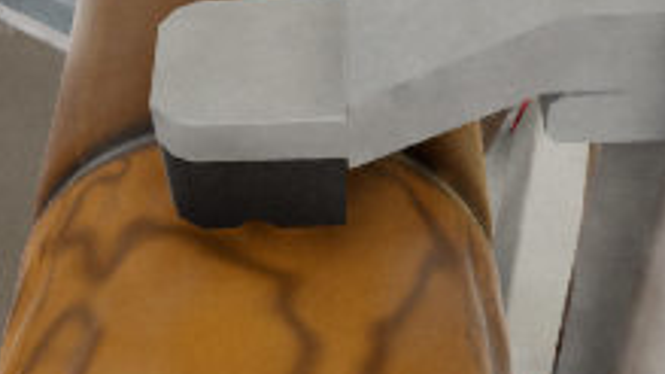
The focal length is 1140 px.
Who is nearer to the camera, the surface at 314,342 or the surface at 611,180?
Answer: the surface at 314,342
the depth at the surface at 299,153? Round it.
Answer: 4 inches
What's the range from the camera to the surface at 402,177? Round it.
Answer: 5 inches
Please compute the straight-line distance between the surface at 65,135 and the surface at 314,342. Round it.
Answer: 2 inches
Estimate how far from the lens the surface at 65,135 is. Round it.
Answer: 5 inches
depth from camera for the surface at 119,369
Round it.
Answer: 4 inches
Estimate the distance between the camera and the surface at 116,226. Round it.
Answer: 5 inches
